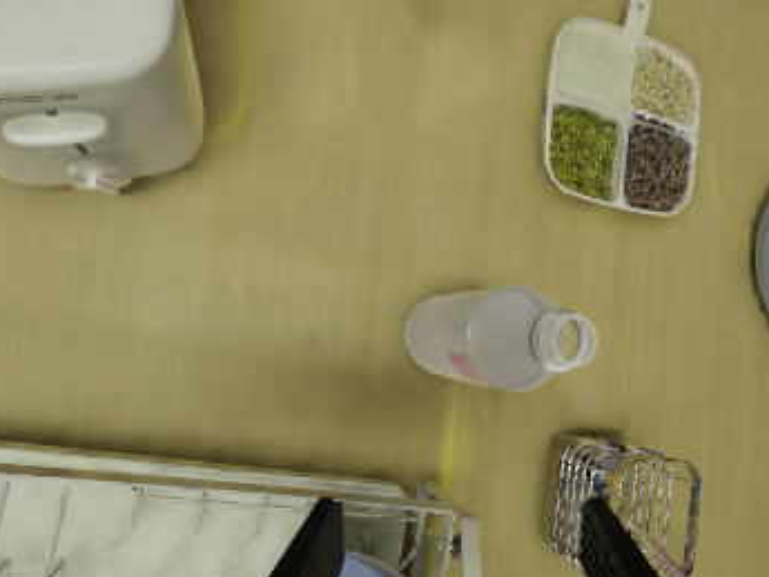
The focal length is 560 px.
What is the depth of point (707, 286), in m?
0.557
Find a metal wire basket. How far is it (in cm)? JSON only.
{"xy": [558, 482], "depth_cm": 47.9}
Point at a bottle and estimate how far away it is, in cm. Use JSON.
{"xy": [469, 341], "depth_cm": 31.5}
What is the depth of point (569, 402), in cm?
49.9
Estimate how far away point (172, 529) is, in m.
0.372
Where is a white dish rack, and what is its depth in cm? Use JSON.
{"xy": [446, 540], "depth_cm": 36.8}
